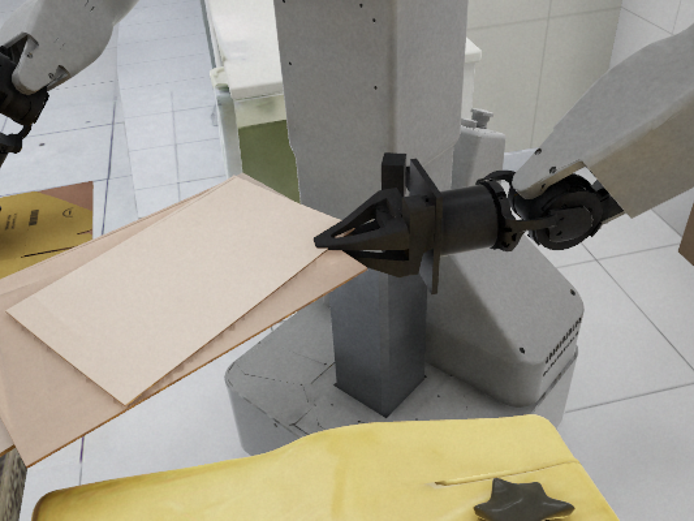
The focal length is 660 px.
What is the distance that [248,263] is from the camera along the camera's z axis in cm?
55.1

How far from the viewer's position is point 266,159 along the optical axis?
1.687 m

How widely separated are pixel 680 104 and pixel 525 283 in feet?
2.201

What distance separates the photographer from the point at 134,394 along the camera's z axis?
0.441m

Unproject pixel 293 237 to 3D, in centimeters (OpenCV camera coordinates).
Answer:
(-4.6, -2.0, 57.6)

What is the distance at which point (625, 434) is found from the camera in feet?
4.574

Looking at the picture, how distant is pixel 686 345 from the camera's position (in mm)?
1581

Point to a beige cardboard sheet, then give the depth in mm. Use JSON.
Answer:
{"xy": [160, 292], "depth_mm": 527}

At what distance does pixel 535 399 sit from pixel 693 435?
469 millimetres

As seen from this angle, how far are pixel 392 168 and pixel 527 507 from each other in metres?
0.335

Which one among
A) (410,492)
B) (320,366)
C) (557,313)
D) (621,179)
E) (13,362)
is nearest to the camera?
(410,492)

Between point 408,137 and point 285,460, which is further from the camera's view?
point 408,137

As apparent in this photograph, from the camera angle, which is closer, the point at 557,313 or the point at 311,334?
the point at 557,313

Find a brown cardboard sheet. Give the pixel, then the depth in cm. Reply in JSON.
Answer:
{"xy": [47, 383], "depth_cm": 45.8}

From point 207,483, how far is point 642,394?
1272 millimetres

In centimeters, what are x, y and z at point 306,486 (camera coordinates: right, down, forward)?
(-2.7, 15.0, 44.1)

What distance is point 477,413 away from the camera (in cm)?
114.4

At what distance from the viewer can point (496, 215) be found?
0.568 m

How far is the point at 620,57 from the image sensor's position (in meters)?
2.023
